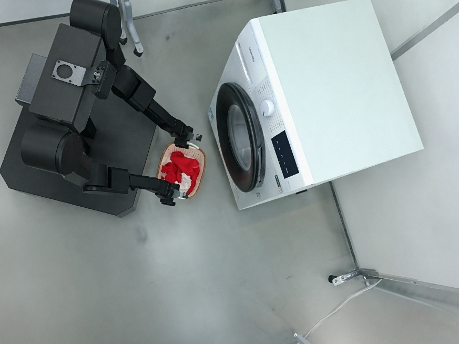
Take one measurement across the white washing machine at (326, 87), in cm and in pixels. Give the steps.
True size ≈ 81.7 cm
Edge pixels: (211, 126), (394, 65)
Size in the image = sqrt((394 - 211)^2 + (126 - 65)^2) = 193 px
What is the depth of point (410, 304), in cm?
203.2
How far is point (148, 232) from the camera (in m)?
1.777
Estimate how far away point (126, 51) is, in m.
1.871
